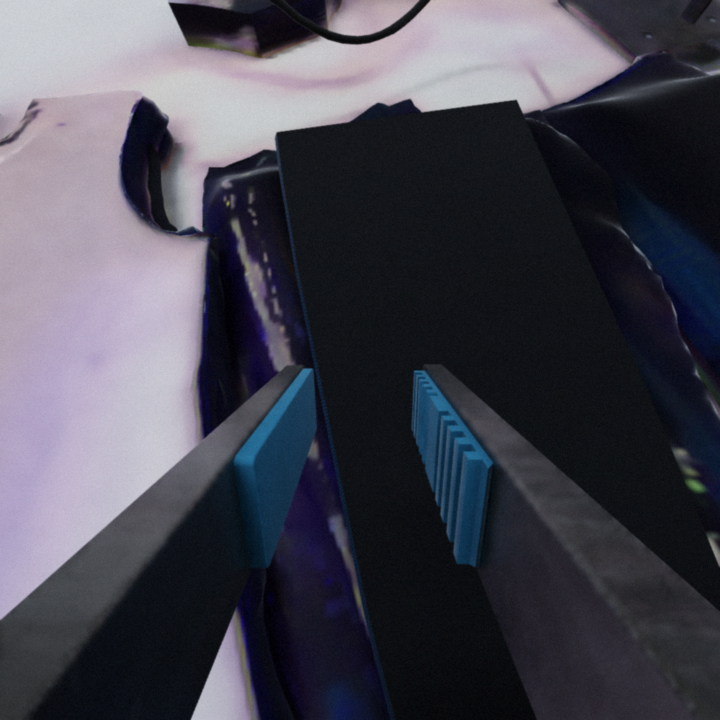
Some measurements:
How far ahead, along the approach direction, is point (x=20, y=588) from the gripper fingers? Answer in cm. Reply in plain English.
Around 2.8 centimetres to go.
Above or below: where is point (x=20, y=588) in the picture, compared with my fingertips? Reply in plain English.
In the picture, point (x=20, y=588) is below the fingertips.
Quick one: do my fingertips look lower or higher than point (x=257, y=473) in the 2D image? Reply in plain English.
In the 2D image, the fingertips appear higher than point (x=257, y=473).
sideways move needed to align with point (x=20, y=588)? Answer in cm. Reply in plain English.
19.4 centimetres left or so.
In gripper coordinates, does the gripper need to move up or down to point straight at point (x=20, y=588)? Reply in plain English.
Shift down.
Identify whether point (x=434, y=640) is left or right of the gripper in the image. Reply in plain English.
Should be right.
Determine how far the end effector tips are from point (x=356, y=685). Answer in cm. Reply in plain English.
The gap is 17.9 centimetres.
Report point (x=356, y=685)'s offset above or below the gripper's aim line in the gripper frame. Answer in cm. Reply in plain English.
Move 17.8 centimetres down.
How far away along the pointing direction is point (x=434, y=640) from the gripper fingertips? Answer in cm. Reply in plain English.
About 1.9 centimetres along the axis.
